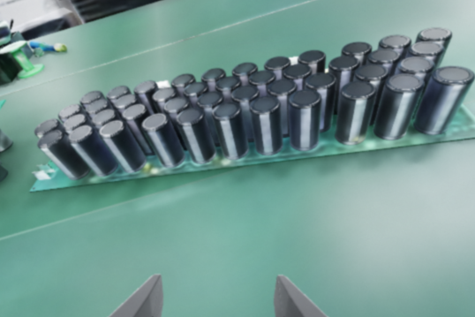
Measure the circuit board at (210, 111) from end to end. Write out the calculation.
True span: about 50.7 cm
Edge pixels: (34, 133), (473, 80)
Apparent span = sqrt((473 - 34)^2 + (133 - 80)^2) = 442 px
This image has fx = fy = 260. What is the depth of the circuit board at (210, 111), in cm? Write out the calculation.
Distance = focal length * true span / apparent span = 260 * 50.7 / 442 = 29.8 cm
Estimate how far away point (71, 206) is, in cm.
35.1
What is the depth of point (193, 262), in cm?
26.4
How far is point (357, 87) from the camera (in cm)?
28.1
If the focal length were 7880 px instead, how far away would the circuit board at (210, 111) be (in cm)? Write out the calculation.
Distance = focal length * true span / apparent span = 7880 * 50.7 / 442 = 903.9 cm
